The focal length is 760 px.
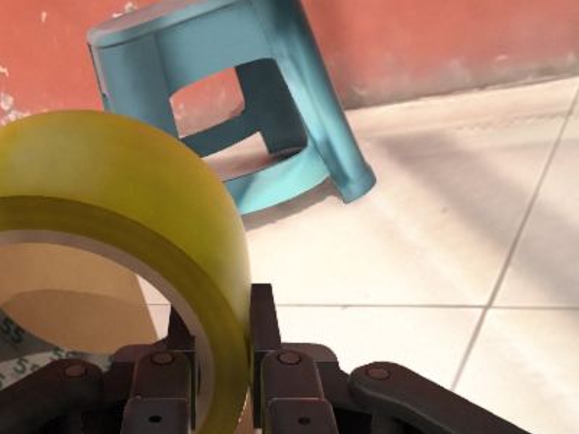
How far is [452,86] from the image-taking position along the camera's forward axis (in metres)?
1.212

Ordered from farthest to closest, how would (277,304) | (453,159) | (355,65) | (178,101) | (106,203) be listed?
(178,101) → (355,65) → (453,159) → (277,304) → (106,203)

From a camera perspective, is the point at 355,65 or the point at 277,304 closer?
the point at 277,304

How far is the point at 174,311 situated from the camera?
0.611 feet

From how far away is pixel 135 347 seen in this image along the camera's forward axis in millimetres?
174

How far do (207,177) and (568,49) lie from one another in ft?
3.366

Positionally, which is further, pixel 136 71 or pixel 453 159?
pixel 453 159

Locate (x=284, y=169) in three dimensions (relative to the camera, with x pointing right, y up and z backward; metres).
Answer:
(-0.007, 0.055, -0.898)

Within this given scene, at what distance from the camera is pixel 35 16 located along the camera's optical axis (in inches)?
58.29

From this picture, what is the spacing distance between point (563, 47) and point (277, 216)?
19.28 inches

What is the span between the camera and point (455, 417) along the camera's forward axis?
14.4 centimetres

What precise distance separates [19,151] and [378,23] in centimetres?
109.1

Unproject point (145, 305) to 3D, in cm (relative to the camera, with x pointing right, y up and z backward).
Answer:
(-7.5, -4.6, -38.8)

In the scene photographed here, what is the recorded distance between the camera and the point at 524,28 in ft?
3.711

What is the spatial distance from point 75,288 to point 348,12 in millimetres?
980

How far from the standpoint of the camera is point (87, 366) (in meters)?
0.155

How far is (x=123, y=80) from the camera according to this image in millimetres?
843

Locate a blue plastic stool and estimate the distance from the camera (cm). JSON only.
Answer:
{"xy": [207, 35], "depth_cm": 85.0}
